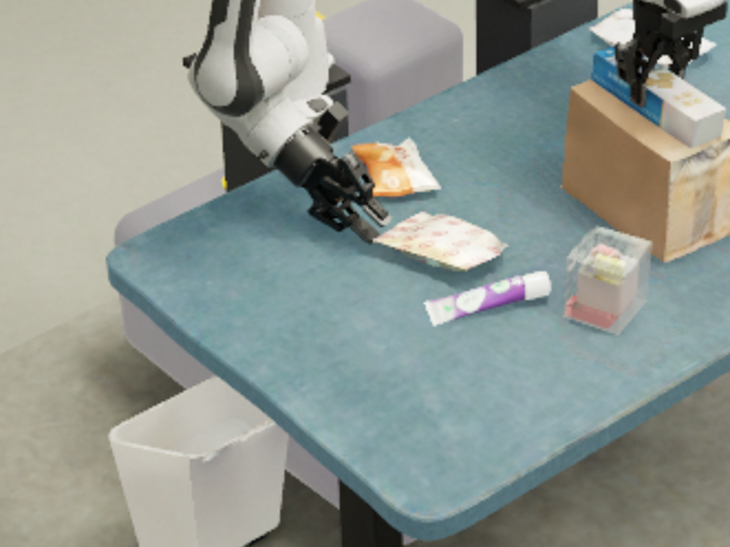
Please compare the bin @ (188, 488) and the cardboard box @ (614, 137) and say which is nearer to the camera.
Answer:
The cardboard box is in front.
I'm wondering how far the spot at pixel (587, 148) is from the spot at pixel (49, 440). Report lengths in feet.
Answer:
Somewhere around 4.2 feet.
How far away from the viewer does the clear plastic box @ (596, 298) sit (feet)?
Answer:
Looks like 10.7 feet.
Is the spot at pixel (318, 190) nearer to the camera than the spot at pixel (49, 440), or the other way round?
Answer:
Going with the spot at pixel (318, 190).
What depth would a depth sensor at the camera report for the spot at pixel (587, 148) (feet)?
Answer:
The spot at pixel (587, 148) sits about 11.4 feet away.
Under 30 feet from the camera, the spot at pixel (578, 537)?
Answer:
Yes.
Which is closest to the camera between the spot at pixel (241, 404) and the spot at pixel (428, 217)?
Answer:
The closer one is the spot at pixel (428, 217).
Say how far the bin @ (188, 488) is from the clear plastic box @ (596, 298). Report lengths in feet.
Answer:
I get 3.0 feet.
